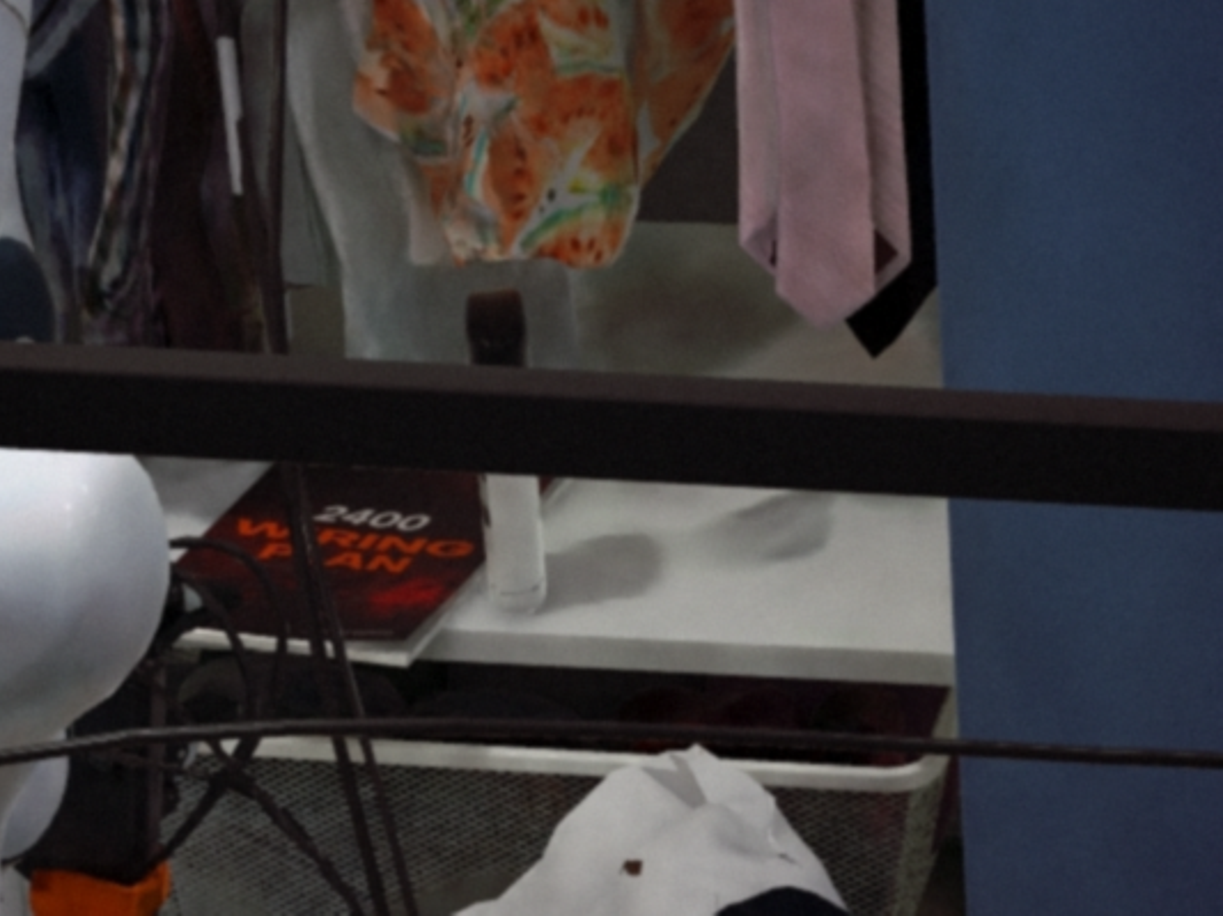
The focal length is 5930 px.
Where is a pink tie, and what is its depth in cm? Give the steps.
Position in the image: (813, 92)
Opposite edges: (739, 166), (903, 162)
Span in the image = √((903 − 739)² + (166 − 162)²) = 164 px
Actual span ≈ 7.2 cm
Distance = focal length × actual span / span in the image = 5930 × 7.2 / 164 = 260.3 cm
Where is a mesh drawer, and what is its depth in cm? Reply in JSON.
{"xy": [930, 781], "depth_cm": 266.9}
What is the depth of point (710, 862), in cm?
254.0
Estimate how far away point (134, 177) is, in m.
2.686
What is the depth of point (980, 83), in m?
2.309
